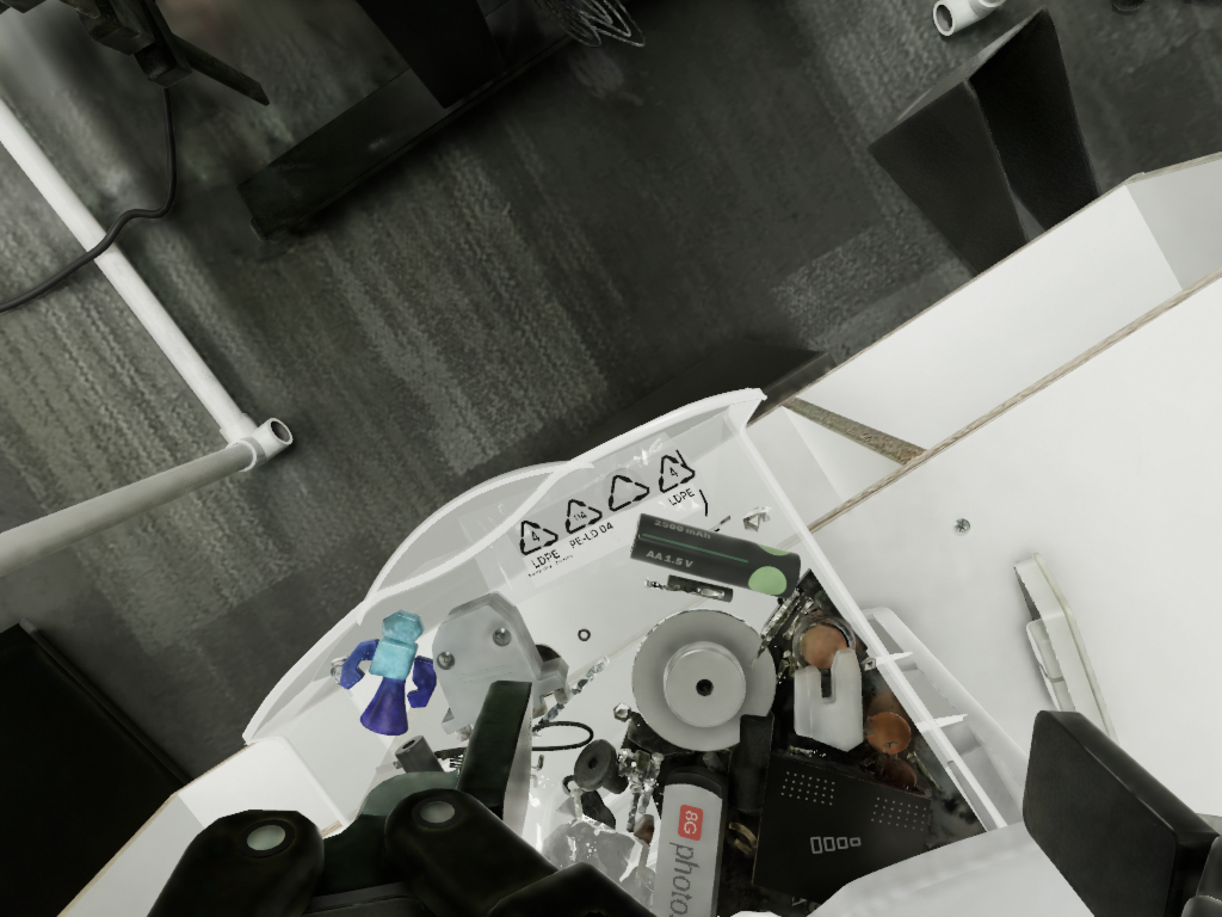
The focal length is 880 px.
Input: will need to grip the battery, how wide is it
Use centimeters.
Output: 1.4 centimeters
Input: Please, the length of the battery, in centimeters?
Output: 5.0 centimeters
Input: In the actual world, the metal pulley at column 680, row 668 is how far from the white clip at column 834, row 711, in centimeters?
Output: 4.6 centimeters
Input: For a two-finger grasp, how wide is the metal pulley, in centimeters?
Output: 4.3 centimeters
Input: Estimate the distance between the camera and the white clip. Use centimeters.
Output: 25.6 centimeters
